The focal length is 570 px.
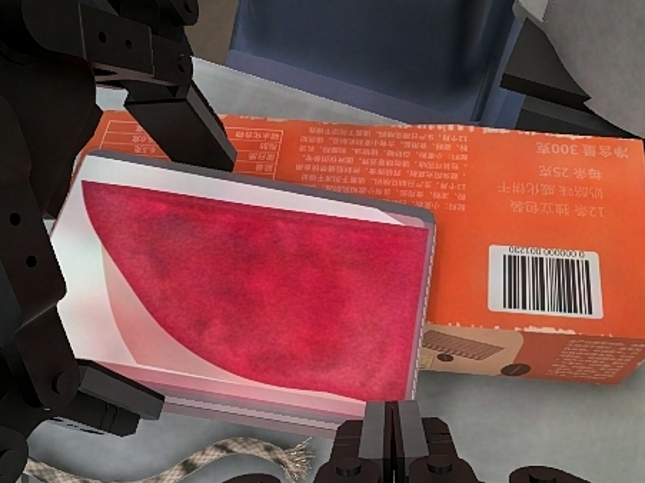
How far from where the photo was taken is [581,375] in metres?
0.22

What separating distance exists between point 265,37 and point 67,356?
1.477 feet

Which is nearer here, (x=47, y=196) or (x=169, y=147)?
(x=47, y=196)

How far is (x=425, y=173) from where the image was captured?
0.723ft

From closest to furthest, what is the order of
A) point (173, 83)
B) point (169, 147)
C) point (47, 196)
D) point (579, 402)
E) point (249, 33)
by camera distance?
point (47, 196) < point (173, 83) < point (169, 147) < point (579, 402) < point (249, 33)

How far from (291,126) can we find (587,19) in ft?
0.53

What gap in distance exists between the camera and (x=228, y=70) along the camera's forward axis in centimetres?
32.7

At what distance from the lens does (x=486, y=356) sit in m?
0.21

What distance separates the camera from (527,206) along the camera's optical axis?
20.9cm

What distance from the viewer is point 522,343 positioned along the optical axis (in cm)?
19.7

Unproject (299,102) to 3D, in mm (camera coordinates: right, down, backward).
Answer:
(-12, -75, -311)

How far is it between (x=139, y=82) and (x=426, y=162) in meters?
0.11

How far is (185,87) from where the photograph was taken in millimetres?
180

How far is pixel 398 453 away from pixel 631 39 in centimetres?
23.3

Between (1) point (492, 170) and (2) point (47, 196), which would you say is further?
(1) point (492, 170)

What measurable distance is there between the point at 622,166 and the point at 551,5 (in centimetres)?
12.8

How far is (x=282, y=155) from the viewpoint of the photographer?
231mm

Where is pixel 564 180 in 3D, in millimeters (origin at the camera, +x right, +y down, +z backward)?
(93, -24, -213)

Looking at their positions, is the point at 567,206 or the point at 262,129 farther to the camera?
the point at 262,129

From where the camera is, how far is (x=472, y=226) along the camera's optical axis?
20.8 cm

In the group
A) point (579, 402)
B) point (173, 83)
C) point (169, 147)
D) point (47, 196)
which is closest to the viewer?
point (47, 196)

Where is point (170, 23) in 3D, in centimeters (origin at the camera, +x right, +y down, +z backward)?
(-4.5, -6.5, -17.8)

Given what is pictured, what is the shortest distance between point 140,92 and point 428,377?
15.3cm
